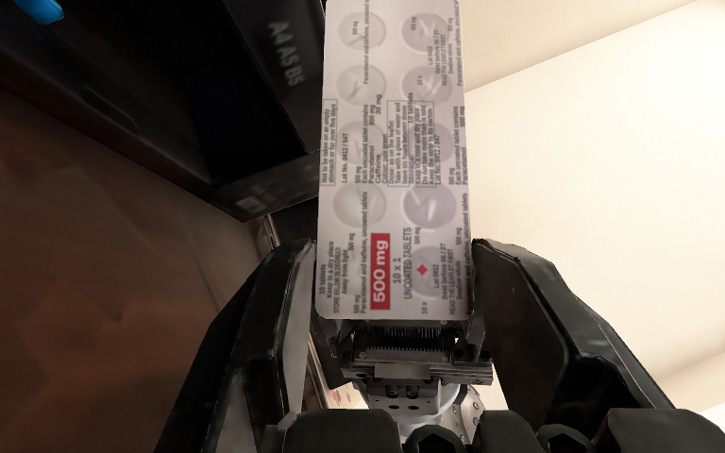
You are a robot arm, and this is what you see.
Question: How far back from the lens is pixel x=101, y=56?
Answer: About 21.0 cm from the camera.

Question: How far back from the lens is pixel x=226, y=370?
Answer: About 5.4 cm from the camera.

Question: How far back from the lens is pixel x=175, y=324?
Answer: About 20.6 cm from the camera.

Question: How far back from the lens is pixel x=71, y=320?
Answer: About 14.1 cm from the camera.

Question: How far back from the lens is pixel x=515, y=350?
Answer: About 7.8 cm from the camera.

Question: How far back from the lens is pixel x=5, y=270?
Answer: About 12.3 cm from the camera.

